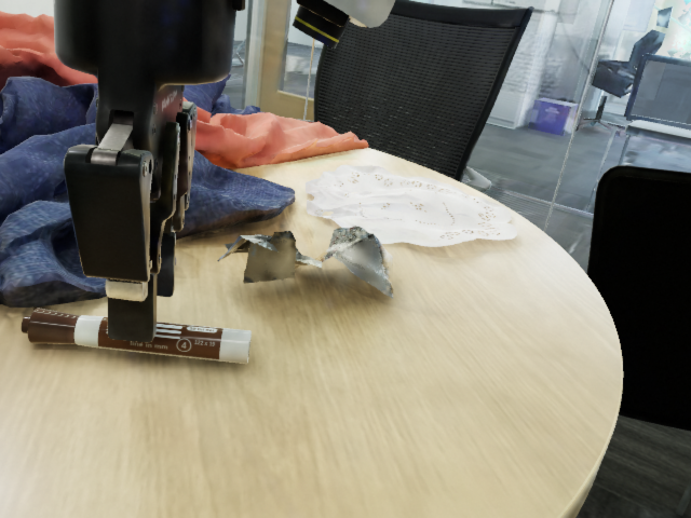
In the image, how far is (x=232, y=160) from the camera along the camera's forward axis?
2.165ft

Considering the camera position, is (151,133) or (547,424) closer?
(151,133)

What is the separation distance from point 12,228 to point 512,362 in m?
0.319

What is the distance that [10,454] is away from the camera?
0.248 meters

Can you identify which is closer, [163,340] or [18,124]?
[163,340]

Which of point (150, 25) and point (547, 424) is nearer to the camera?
point (150, 25)

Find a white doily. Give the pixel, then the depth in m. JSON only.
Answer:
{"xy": [384, 229], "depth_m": 0.556}

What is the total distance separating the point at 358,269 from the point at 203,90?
1.531 ft

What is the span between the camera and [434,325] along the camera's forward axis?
408 mm

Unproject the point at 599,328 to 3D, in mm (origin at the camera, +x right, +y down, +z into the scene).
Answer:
(180, 49, 440)

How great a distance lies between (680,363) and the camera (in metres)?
0.748

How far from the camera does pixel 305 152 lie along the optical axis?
760 millimetres

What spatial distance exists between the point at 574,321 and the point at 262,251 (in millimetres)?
231

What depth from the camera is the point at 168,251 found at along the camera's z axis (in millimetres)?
328

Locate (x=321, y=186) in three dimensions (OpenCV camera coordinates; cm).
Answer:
(-2.6, -7.8, 64.9)

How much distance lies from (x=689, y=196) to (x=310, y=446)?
58.1 cm

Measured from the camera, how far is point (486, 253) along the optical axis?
1.797 ft

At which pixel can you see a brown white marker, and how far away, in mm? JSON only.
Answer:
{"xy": [220, 341], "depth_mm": 322}

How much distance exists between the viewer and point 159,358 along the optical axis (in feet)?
1.069
